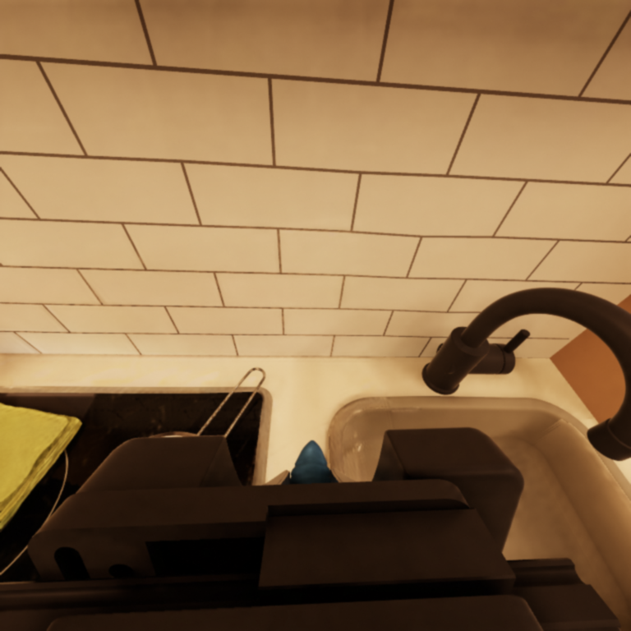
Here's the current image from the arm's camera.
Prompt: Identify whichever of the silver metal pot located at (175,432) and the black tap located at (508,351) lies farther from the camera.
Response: black tap

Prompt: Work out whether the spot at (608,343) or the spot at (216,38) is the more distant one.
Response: spot at (608,343)

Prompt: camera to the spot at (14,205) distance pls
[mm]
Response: 153

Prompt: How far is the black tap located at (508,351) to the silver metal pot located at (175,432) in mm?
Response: 278

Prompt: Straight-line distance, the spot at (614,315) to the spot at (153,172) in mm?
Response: 249

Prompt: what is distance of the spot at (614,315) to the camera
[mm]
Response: 129

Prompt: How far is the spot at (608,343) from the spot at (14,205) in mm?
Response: 335

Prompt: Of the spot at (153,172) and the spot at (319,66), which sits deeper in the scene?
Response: spot at (153,172)

